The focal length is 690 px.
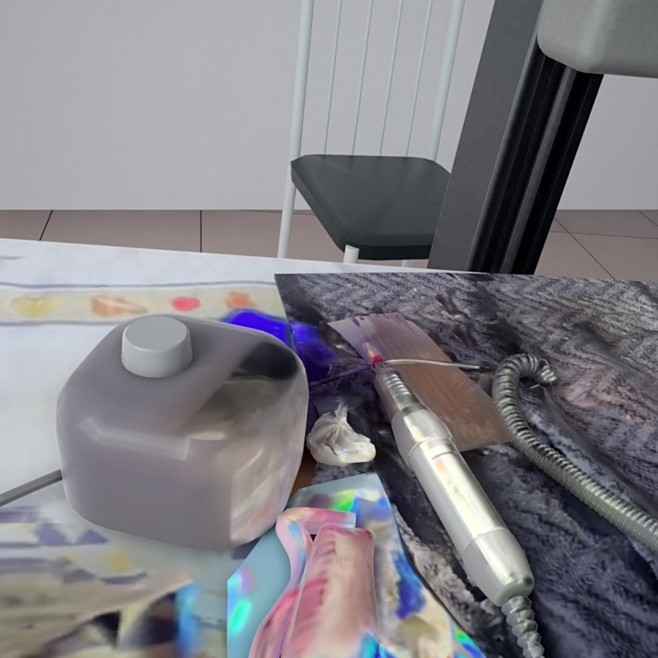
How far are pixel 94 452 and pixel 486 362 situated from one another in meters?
0.219

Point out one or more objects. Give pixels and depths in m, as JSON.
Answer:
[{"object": "silver nail drill handpiece", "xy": [428, 459], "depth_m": 0.287}, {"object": "grey coiled drill cord", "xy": [620, 511], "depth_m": 0.289}]

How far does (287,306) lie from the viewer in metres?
0.412

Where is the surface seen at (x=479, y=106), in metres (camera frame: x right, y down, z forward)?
(0.180, -0.266, 0.831)

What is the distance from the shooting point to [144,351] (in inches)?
9.75

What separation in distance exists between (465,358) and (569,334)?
0.083 metres

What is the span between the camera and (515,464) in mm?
315

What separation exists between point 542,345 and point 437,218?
885 millimetres

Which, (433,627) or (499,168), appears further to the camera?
(499,168)

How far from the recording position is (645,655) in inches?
9.69

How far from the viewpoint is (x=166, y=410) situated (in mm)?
238

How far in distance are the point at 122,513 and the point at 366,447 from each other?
102mm

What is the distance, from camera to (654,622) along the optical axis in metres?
0.258

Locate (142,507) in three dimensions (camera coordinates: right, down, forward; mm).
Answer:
(-66, 63, 245)

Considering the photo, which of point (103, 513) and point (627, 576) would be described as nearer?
point (103, 513)

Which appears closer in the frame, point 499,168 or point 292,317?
point 292,317

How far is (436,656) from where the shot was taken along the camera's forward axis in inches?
8.69

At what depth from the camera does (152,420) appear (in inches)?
9.29
